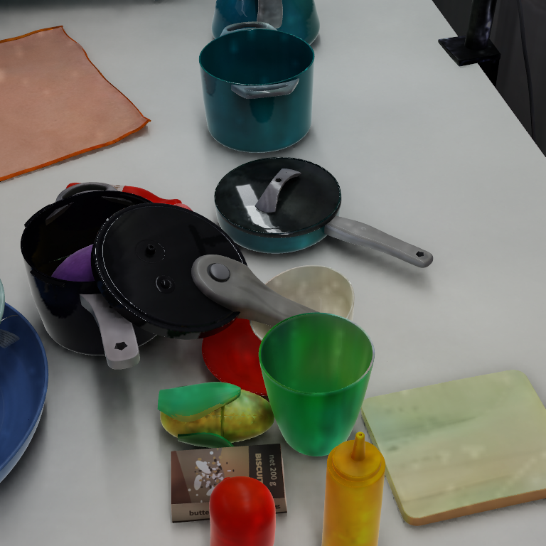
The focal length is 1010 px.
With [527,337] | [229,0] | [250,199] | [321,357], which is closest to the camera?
[321,357]

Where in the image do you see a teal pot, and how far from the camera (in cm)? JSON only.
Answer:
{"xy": [269, 104], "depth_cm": 95.4}

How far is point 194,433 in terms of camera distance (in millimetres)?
698

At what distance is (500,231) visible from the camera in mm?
895

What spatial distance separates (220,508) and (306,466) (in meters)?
0.109

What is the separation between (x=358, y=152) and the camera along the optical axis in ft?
3.265

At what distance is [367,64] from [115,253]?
0.504 m

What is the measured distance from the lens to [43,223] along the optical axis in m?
0.802

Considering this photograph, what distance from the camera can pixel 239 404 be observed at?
699 mm

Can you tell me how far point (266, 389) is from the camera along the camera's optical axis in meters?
0.679

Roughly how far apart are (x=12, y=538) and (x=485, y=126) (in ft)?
2.039

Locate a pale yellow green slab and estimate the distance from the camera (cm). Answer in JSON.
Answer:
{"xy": [452, 467], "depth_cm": 68.7}

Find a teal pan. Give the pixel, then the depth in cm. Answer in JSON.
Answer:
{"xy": [417, 259], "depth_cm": 83.0}

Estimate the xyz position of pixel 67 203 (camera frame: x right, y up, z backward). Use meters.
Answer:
(-0.166, 0.056, -0.812)

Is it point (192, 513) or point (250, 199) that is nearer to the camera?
point (192, 513)

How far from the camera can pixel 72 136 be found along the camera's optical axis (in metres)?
1.026

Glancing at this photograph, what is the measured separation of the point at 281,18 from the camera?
109.9cm

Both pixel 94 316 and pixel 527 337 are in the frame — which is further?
pixel 527 337

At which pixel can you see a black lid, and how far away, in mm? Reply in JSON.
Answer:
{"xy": [189, 267], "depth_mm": 744}

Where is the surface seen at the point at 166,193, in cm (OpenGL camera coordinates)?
(-10.1, 7.6, -95.2)

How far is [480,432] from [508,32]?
97.7 cm

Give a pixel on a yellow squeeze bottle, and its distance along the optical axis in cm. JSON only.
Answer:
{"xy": [365, 461], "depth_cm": 58.6}
